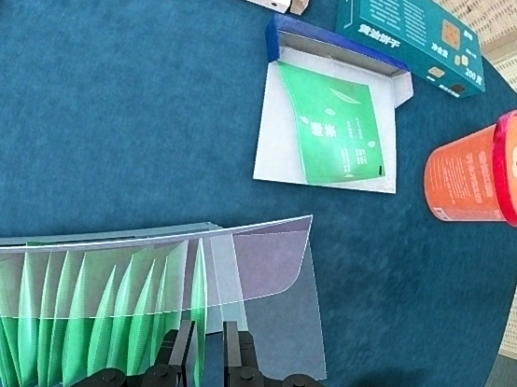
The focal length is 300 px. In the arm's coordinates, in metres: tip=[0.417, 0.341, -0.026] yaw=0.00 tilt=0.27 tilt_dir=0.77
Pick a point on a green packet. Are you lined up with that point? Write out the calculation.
Green packet: at (337, 137)
Where the gripper would land: (204, 330)
Offset right in the picture ≈ 0.127 m
Offset up in the picture ≈ 0.124 m
Picture right, in the arm's axes = (cos(yaw), sin(yaw)) = (cos(0.00), sin(0.00)) = (1.000, 0.000)
Picture up, in the arm's axes = (-sin(yaw), cos(yaw)) = (0.000, 1.000)
Move = offset right · picture right + offset up · picture up = 0.127 · (1.000, 0.000) + 0.124 · (0.000, 1.000) = (0.127, 0.124) m
Goal = tip + move = (0.417, 0.341) + (0.127, 0.124) = (0.544, 0.465) m
Distance to move = √(0.127² + 0.124²) = 0.177 m
Lined up (within 0.02 m)? 0.177 ≥ 0.02, so no
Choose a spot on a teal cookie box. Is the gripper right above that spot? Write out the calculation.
Teal cookie box: at (368, 1)
Where the gripper would land: (204, 330)
Offset right in the picture ≈ 0.162 m
Offset up in the picture ≈ 0.258 m
Picture right, in the arm's axes = (cos(yaw), sin(yaw)) = (cos(0.00), sin(0.00)) = (1.000, 0.000)
Picture up, in the arm's axes = (-sin(yaw), cos(yaw)) = (0.000, 1.000)
Move = offset right · picture right + offset up · picture up = 0.162 · (1.000, 0.000) + 0.258 · (0.000, 1.000) = (0.162, 0.258) m
Goal = tip + move = (0.417, 0.341) + (0.162, 0.258) = (0.579, 0.599) m
Distance to move = √(0.162² + 0.258²) = 0.305 m
Lined up (within 0.02 m)? 0.305 ≥ 0.02, so no
